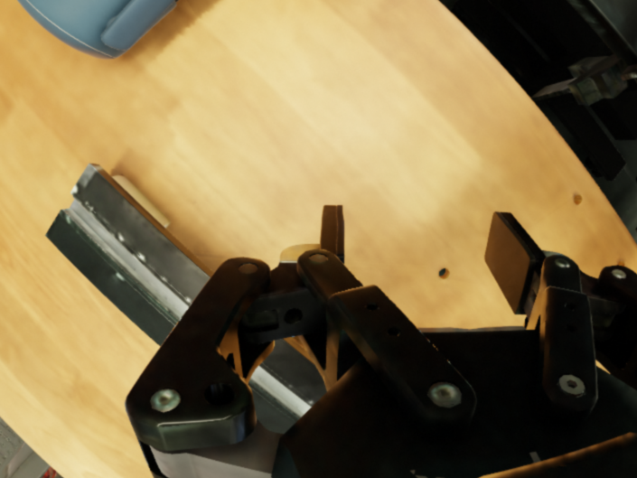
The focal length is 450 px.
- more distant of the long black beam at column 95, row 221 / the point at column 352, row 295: the long black beam at column 95, row 221
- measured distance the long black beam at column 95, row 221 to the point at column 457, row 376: 0.291 metres
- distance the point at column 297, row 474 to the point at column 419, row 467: 0.020 metres
